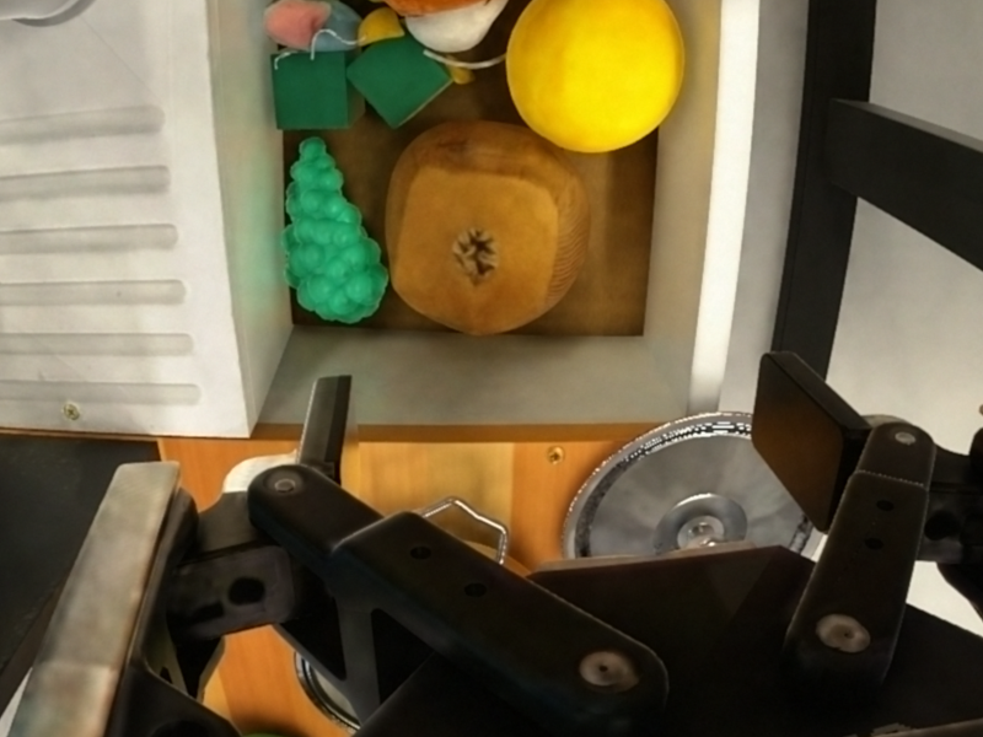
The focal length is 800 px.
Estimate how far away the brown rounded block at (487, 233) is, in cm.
27.7
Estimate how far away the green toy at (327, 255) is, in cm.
31.9
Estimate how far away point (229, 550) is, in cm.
10.6
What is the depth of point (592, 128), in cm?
25.2
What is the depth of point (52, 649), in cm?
7.3
